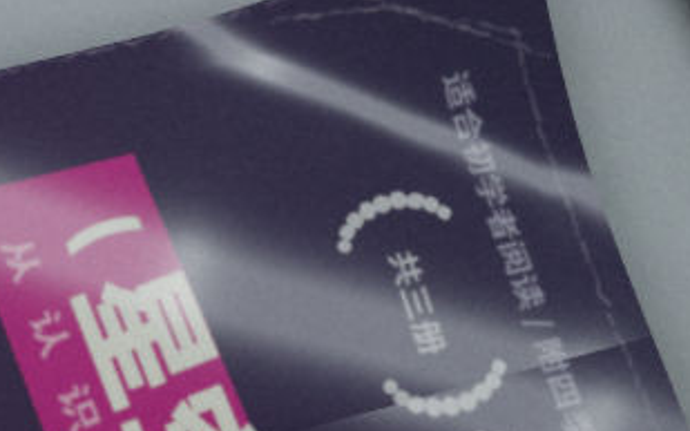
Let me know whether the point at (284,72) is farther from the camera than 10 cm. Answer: yes
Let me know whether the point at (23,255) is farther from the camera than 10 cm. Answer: yes
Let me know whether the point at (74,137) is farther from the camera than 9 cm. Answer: yes
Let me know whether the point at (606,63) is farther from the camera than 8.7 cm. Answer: yes
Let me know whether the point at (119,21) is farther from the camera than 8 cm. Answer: yes
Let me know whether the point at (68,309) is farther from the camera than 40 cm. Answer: no
